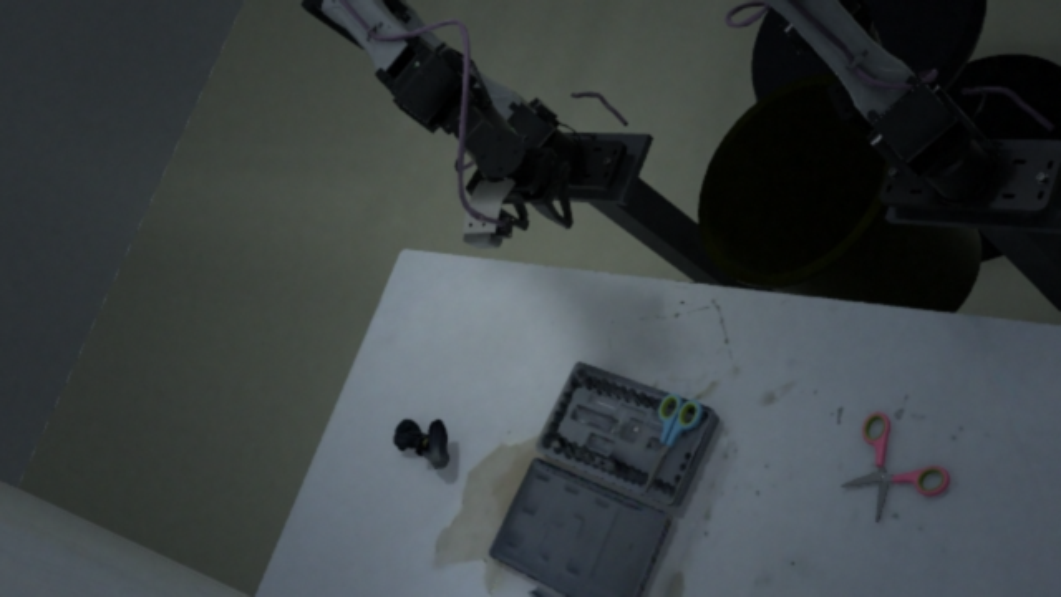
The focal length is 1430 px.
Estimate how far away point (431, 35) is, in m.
1.805
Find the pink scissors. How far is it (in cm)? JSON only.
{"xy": [884, 478], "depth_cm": 149.7}
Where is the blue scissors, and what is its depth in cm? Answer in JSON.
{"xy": [670, 433], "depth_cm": 167.9}
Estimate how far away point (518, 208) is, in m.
1.756
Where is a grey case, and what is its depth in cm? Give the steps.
Position in the image: (549, 526)
Endpoints: (557, 591), (602, 484)
Size in pixels = √((602 − 557)² + (591 − 484)²) = 116 px
Real size ≈ 13.9 cm
Distance from the camera = focal length × real size ÷ size in pixels = 1430 × 13.9 ÷ 116 = 171.4 cm
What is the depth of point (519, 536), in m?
1.797
